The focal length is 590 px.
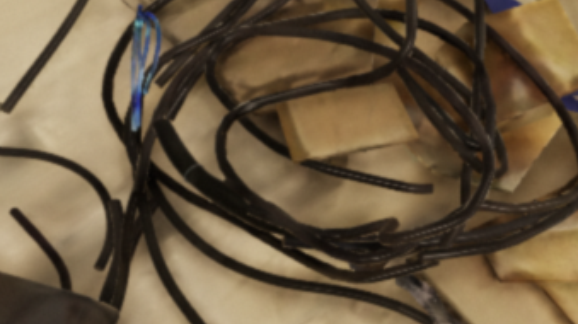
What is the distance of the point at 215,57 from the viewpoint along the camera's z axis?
349mm

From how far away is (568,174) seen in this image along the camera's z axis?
348 millimetres

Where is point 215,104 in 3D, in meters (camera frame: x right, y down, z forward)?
(-0.042, -0.034, 0.384)

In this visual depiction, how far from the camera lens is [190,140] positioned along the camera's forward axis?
36.6 centimetres

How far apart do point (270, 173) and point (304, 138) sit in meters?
0.041

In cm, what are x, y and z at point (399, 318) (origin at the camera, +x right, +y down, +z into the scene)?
(5.7, 8.0, 29.1)

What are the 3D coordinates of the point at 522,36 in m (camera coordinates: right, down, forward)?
(0.139, -0.074, 0.341)

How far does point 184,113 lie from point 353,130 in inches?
4.58

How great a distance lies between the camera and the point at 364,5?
0.336 metres

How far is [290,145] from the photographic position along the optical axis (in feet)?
1.049

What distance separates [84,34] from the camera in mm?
423

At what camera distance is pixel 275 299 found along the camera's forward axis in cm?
30.0

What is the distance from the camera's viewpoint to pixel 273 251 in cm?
31.7

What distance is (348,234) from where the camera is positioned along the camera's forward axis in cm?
27.1
